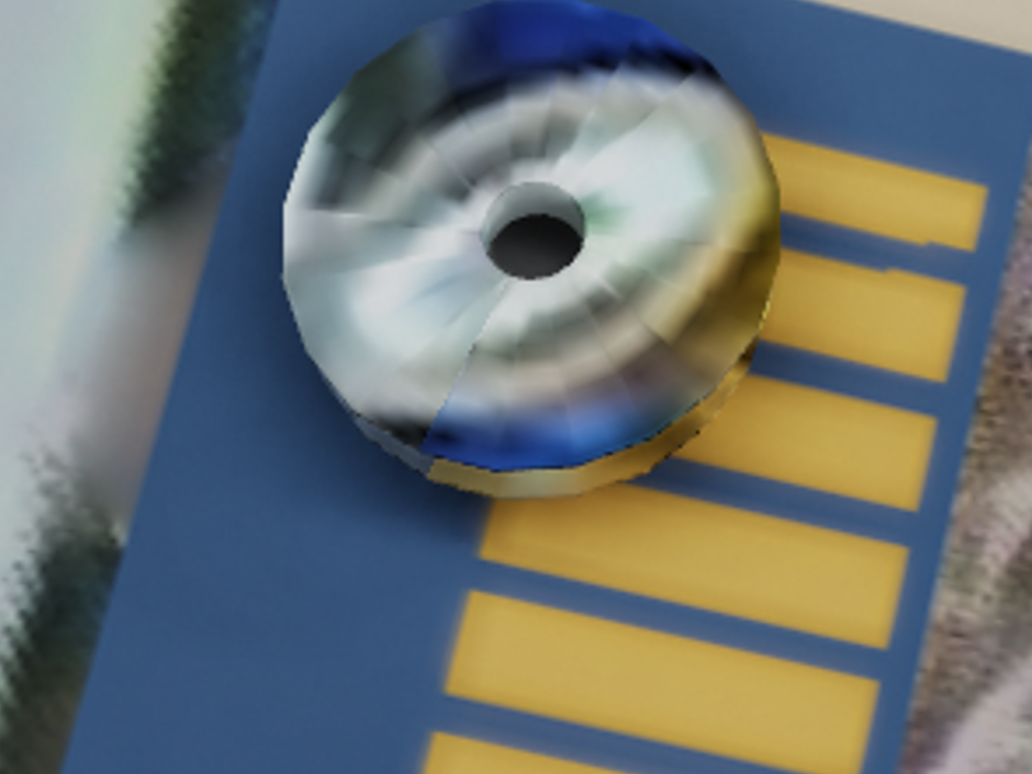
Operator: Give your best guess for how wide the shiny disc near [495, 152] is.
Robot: about 1.5 inches
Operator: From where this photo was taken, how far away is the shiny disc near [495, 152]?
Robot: about 12.3 inches
